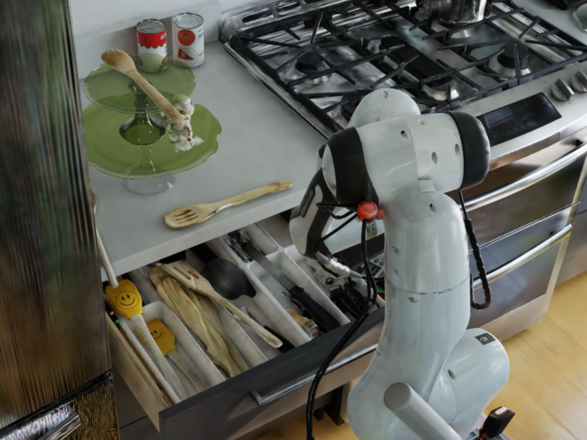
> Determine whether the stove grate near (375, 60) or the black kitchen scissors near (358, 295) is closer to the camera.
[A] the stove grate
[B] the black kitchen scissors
B
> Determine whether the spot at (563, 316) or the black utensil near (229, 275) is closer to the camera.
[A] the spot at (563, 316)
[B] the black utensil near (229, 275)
B
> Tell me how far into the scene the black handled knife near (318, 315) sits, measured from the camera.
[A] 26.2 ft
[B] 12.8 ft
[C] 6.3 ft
C
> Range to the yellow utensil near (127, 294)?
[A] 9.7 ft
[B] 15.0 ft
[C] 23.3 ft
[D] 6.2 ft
D
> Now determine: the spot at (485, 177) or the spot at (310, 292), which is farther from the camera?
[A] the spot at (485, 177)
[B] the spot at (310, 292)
A
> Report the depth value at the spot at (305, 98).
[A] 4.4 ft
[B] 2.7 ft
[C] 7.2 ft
C
